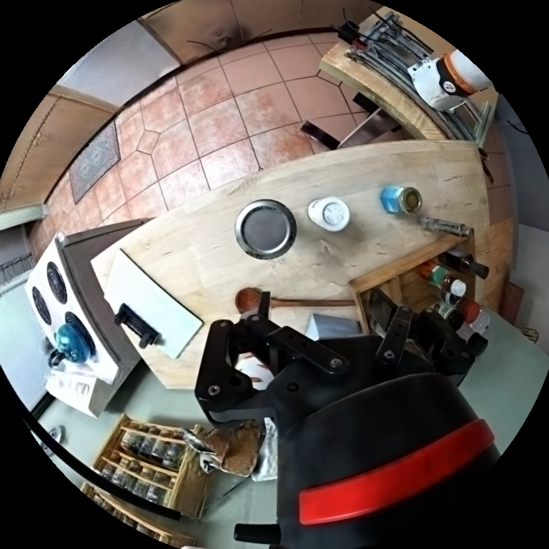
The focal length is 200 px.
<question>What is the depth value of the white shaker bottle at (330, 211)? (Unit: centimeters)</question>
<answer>Somewhere near 26.8 centimeters.</answer>
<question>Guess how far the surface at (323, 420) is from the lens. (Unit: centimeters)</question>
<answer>It's 4.2 centimeters away.</answer>
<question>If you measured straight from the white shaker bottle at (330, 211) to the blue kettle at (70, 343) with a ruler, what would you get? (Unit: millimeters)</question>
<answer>~981 millimeters</answer>
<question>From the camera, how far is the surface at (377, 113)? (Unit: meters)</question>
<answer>The surface at (377, 113) sits about 0.451 meters away.</answer>
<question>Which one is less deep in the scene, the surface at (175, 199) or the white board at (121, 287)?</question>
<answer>The white board at (121, 287) is nearer the lens.</answer>
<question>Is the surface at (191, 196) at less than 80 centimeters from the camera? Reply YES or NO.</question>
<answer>NO</answer>
